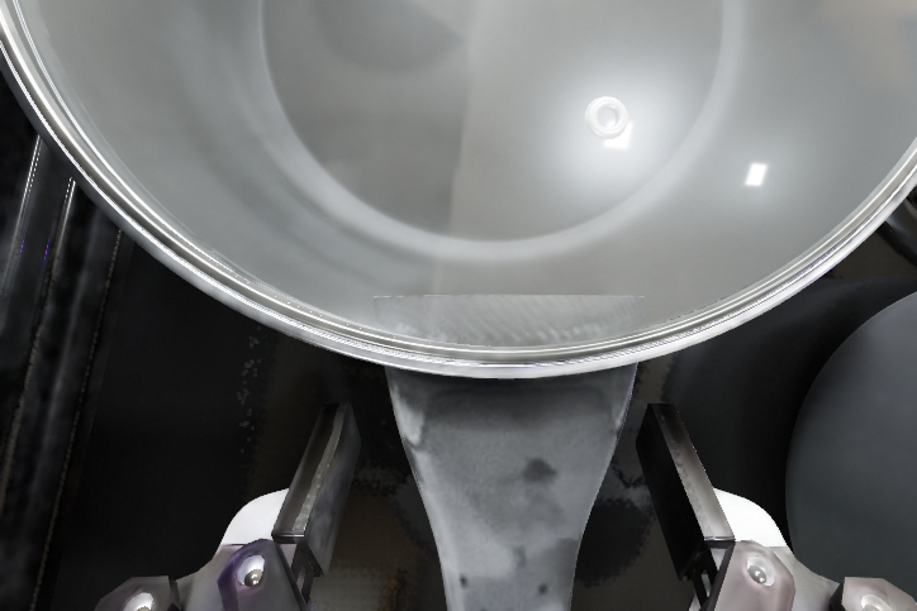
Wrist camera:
<question>Would the gripper still be short of the spot at (222, 316) after advancing 8 centimeters in the direction it points?</question>
<answer>No</answer>
<question>Would the gripper still be short of the spot at (12, 134) after advancing 4 centimeters in the direction it points?</question>
<answer>Yes</answer>
<question>Could you tell me how far to the left or right the spot at (222, 316) is from the fingers?</question>
<answer>Left by 11.7 centimeters</answer>
